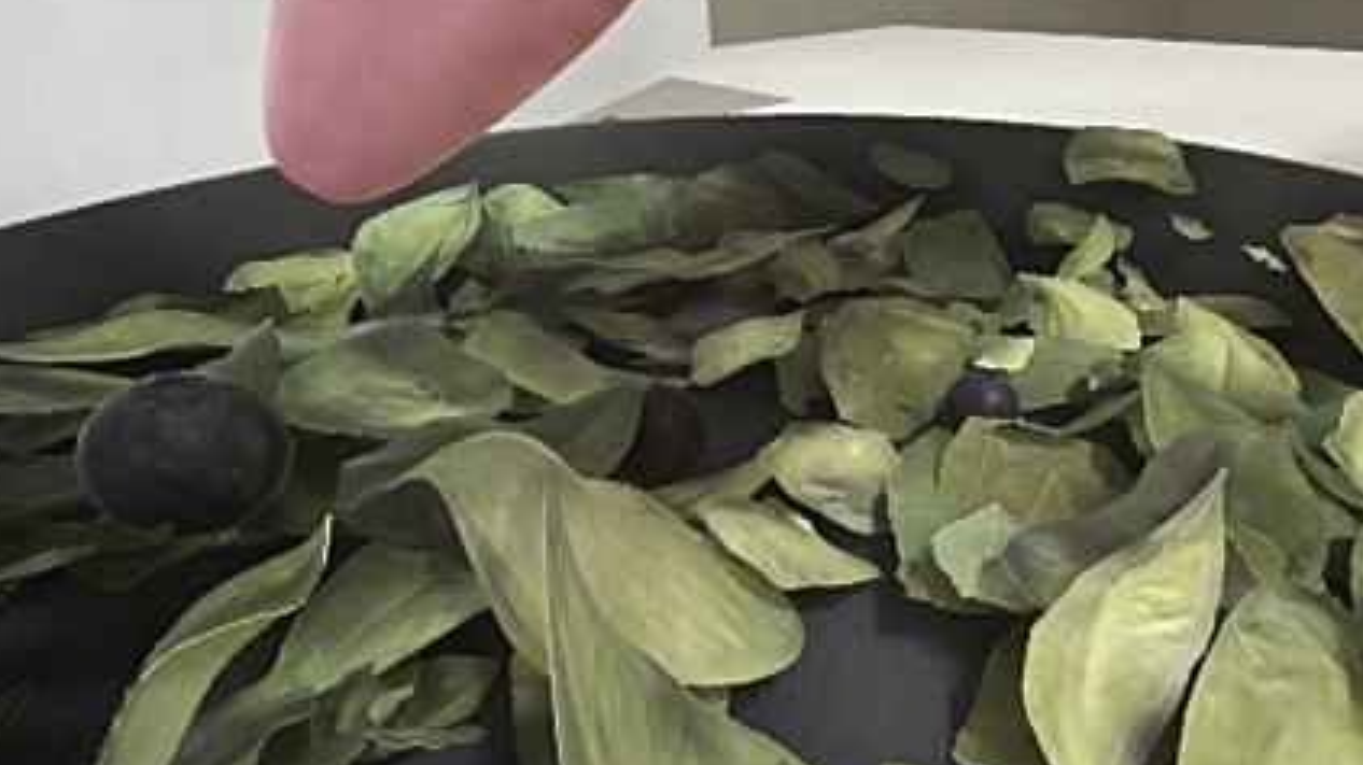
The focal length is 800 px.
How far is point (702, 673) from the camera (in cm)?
6.9
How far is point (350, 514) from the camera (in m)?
0.081
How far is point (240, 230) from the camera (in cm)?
14.2
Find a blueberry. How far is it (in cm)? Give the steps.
Pixel: (137, 476)
Edge pixels: (184, 371), (184, 538)
Size in the image = 538 - 371 = 167 px
Real size ~ 1.6 cm
Distance from the camera = focal length * real size / size in the image = 800 * 1.6 / 167 = 7.7 cm
